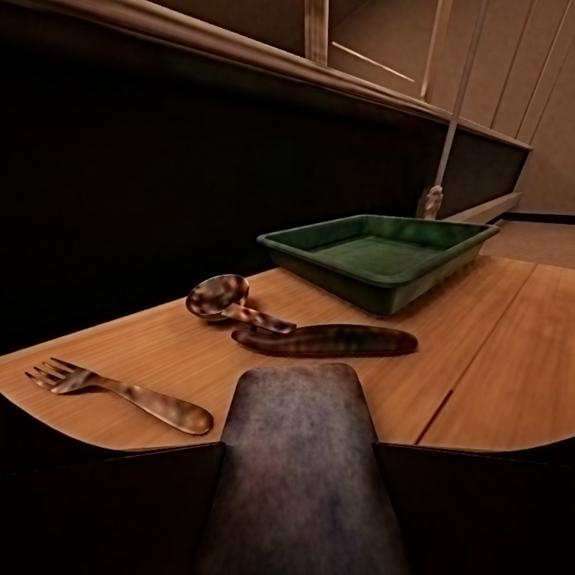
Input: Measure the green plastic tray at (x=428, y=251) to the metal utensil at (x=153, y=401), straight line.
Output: Just about 490 mm.
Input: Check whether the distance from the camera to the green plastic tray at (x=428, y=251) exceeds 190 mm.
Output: Yep
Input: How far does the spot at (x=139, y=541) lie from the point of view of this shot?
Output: 40 mm or so.
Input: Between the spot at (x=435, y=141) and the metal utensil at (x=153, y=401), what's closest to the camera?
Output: The metal utensil at (x=153, y=401) sits closer.
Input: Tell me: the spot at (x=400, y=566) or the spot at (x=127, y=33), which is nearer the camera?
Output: The spot at (x=400, y=566) is in front.
